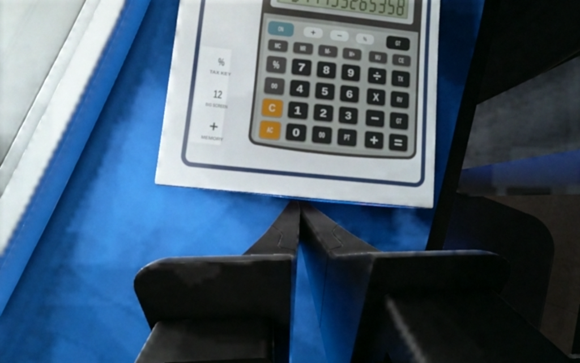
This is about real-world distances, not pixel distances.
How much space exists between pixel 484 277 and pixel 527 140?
0.395m

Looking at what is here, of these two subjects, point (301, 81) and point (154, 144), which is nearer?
point (301, 81)

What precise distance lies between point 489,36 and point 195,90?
0.784 ft

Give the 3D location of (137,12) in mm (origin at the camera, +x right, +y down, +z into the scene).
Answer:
(-107, -118, 136)

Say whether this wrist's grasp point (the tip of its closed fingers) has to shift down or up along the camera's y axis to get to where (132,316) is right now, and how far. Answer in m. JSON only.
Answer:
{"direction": "down", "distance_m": 0.070}

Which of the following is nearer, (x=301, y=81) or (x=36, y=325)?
(x=301, y=81)

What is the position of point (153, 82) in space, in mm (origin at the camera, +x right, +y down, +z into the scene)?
(-98, -71, 139)

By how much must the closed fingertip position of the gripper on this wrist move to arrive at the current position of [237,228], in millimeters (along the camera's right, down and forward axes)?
(-40, 16, 22)

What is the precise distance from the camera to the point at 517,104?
1.017ft

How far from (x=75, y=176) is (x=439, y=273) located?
0.196 meters

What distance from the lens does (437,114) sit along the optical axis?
15.1cm

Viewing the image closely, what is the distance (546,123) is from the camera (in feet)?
0.867

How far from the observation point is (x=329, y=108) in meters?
0.098

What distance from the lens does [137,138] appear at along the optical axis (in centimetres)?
13.5

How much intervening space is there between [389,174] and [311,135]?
44mm

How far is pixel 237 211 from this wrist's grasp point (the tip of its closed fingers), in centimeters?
4.7

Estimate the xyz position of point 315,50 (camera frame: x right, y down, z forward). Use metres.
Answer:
(0.013, -0.067, 0.100)

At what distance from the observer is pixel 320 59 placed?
9.9 cm

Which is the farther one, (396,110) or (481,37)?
(481,37)

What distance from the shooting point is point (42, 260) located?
123 millimetres

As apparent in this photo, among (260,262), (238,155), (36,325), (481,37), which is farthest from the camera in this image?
(481,37)

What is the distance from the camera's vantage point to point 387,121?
3.89 inches

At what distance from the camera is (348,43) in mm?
101

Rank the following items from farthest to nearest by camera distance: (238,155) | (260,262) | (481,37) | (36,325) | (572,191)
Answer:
(572,191) > (481,37) > (36,325) > (238,155) > (260,262)

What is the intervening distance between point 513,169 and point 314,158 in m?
0.404

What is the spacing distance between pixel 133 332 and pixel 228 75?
0.542 feet

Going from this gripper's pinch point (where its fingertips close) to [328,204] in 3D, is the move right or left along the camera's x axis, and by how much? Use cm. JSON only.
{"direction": "right", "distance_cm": 2.3}
